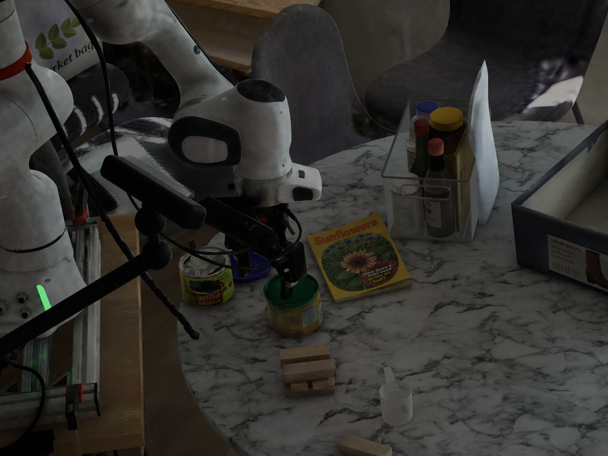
Operator: camera to the cloudy plastic scoop @ column 395, row 400 distance pls
Measure in m. Just the number.
Robot: 2.56
Operator: Now determine: the white upright slab @ column 491, row 184 or the spot at column 247, row 46, which is farther from the camera?
Robot: spot at column 247, row 46
Operator: Could you estimate how far the wooden block @ column 319, row 371 is from the camera, in m? Just the number.
Robot: 2.58
Operator: Between the white upright slab @ column 491, row 184 and the spot at column 346, row 255, what's the distance, in m? Just the number.
Robot: 0.28
Operator: Compute the depth of the yellow rectangular slab @ column 350, row 260 in camera coordinates. Measure in m. Just the number.
Robot: 2.86
